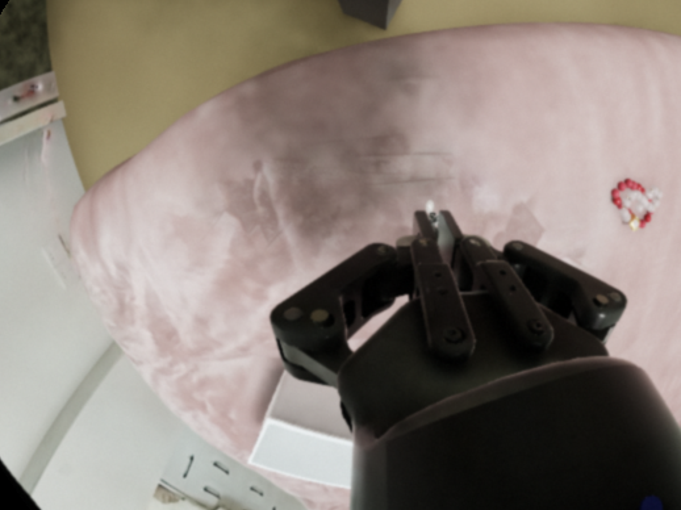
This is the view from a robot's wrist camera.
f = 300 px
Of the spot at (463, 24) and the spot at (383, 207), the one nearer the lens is the spot at (383, 207).
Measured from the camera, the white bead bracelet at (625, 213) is one hundred ninety-seven millimetres away.
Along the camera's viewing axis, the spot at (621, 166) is one hundred ninety-two millimetres out.
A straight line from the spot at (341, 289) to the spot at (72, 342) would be one thousand one hundred ninety-seven millimetres long.
